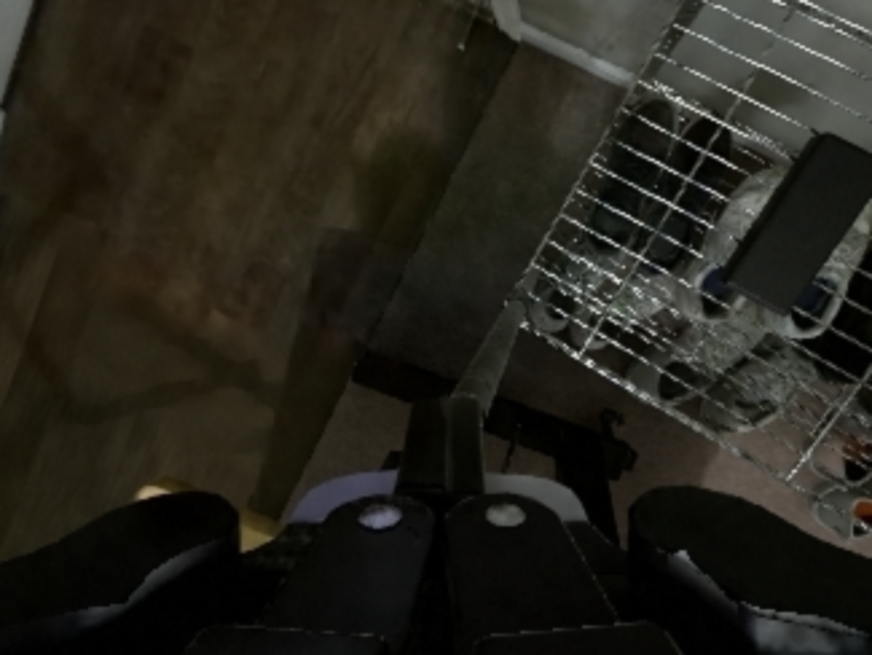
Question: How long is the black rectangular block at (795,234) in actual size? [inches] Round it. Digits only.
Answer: 6

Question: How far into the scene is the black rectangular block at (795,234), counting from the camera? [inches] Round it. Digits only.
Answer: 19

